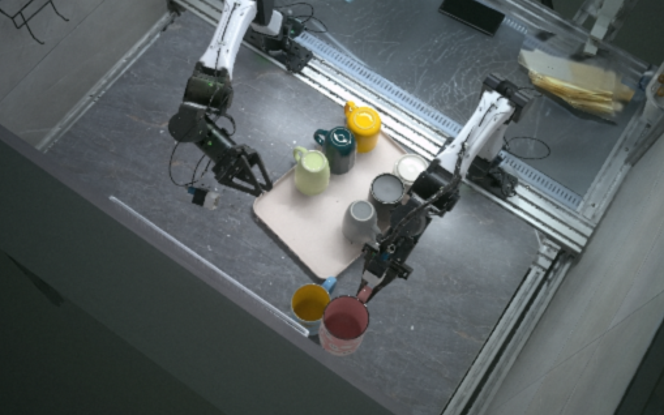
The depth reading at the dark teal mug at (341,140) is 182 centimeters.
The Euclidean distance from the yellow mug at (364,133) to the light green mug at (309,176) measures 17 centimeters.
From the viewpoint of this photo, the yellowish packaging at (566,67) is 204 centimeters away.
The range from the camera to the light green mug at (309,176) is 180 centimeters.
